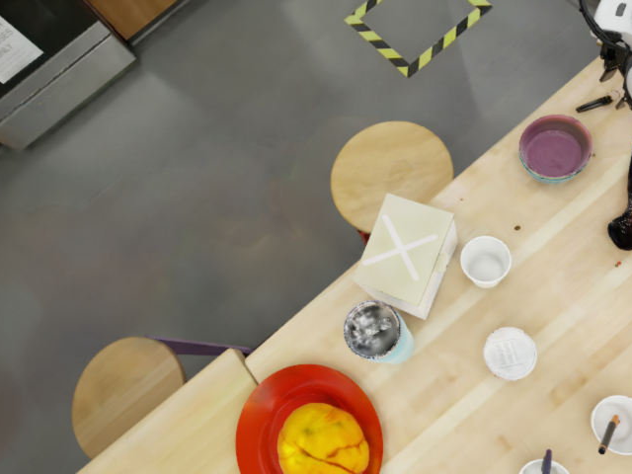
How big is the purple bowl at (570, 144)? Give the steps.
True size ≈ 11.1 cm
Edge pixels: (555, 114), (555, 177)
Size in pixels = 177 − 114 = 63 px
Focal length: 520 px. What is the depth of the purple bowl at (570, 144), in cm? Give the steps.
Depth = focal length × true size ÷ size in pixels = 520 × 11.1 ÷ 63 = 91.6 cm
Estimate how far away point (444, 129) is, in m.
2.113
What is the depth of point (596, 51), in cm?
206.6
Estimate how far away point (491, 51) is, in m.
2.176
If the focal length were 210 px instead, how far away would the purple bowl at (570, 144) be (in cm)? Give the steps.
Depth = focal length × true size ÷ size in pixels = 210 × 11.1 ÷ 63 = 37.0 cm
